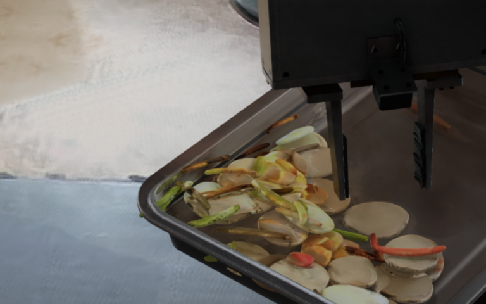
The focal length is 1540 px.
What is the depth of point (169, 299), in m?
2.364
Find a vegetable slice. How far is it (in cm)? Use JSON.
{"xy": [377, 221], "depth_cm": 116.8}
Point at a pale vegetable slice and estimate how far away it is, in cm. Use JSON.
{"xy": [290, 223], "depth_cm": 114.1}
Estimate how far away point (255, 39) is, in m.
2.946
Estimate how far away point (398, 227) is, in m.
1.163
